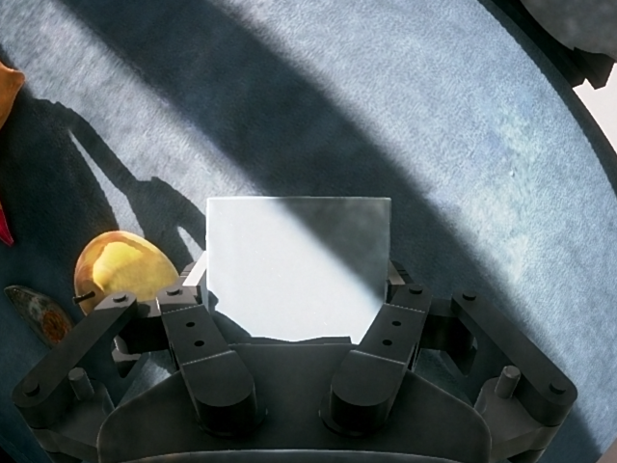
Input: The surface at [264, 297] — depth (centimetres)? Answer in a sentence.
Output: From the look of it, the surface at [264, 297] is 11.9 centimeters from the camera.
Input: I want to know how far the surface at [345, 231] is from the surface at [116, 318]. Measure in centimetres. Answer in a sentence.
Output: The Euclidean distance from the surface at [345, 231] to the surface at [116, 318] measures 8.1 centimeters.
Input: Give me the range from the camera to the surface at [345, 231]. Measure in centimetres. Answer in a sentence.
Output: From the viewpoint of this photo, the surface at [345, 231] is 11.8 centimeters away.
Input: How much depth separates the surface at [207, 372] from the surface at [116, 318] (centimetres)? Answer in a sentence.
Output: From the viewpoint, the surface at [116, 318] is farther than the surface at [207, 372] by approximately 2.8 centimeters.
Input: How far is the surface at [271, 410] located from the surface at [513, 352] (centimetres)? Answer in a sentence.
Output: The Euclidean distance from the surface at [271, 410] to the surface at [513, 352] measures 6.3 centimeters.
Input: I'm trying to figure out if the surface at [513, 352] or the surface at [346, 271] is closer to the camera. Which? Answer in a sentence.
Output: Of the surface at [513, 352] and the surface at [346, 271], the camera is closer to the surface at [513, 352].
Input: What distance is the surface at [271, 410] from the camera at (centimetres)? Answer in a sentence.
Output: Relative to the camera, the surface at [271, 410] sits at a depth of 6.2 centimeters.
